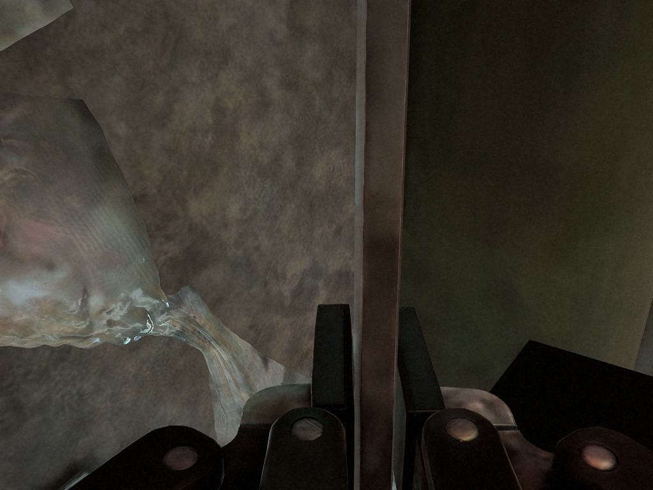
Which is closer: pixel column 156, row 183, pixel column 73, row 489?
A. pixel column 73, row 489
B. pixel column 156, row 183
A.
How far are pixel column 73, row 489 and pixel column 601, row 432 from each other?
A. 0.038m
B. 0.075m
B.
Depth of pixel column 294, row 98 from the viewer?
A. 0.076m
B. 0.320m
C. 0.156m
B.
